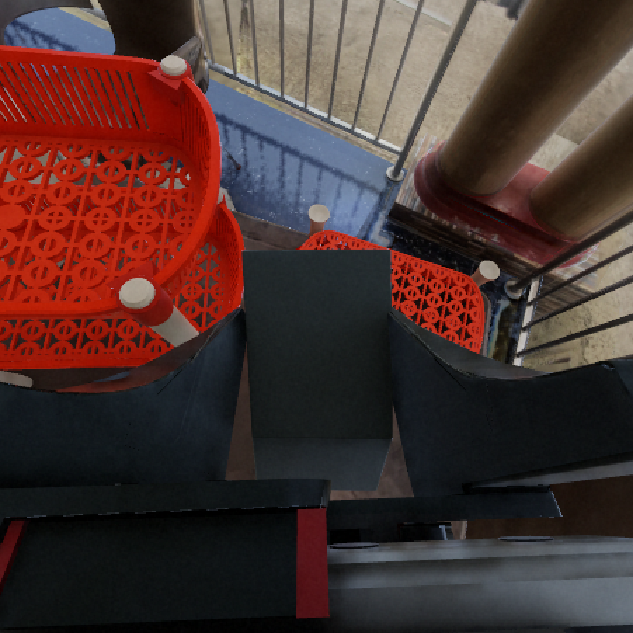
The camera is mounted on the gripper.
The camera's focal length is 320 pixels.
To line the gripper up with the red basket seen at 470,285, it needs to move 23 cm right.
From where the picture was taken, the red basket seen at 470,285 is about 48 cm away.
